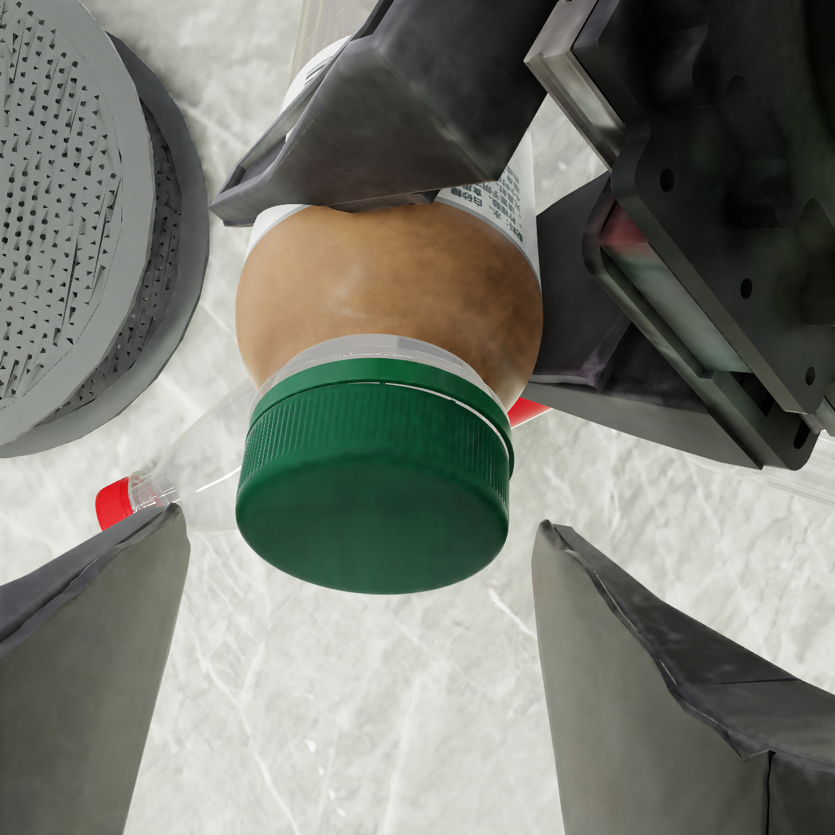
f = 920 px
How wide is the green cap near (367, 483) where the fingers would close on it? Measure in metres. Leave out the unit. 0.037
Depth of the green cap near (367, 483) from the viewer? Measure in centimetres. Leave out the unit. 12.2
